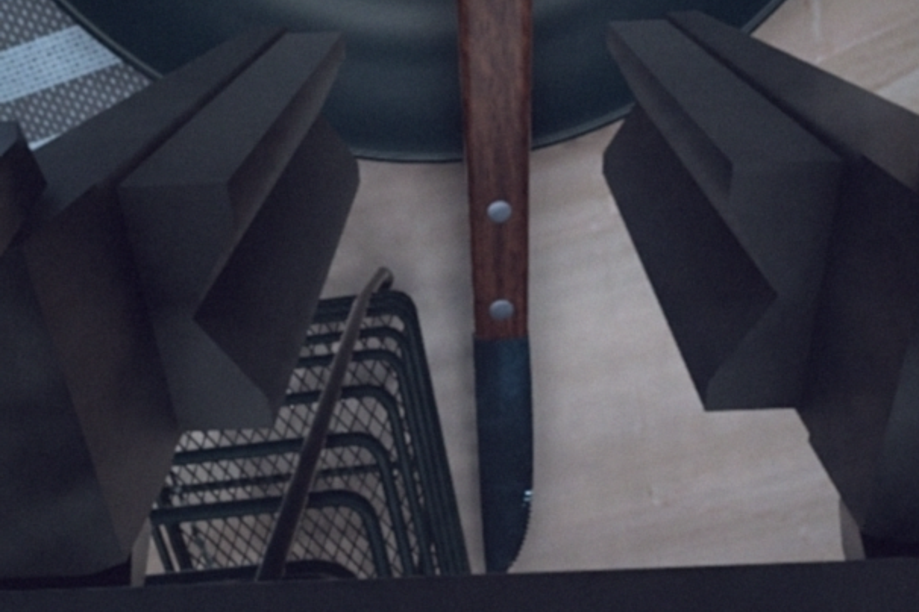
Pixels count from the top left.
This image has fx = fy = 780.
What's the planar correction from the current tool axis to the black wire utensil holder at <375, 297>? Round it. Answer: It's 2cm to the left and 6cm down.
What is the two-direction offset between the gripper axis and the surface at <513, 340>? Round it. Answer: Go 1cm to the right and 8cm down.
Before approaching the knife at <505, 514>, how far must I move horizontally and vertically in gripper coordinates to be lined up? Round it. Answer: You'd move 1cm to the right and 15cm down.
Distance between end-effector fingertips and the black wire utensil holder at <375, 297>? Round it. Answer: The gap is 9cm.
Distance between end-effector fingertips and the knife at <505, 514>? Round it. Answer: The gap is 16cm.
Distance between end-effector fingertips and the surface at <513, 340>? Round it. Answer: The gap is 10cm.
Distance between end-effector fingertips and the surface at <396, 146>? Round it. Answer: The gap is 8cm.
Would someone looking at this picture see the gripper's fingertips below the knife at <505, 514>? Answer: No.
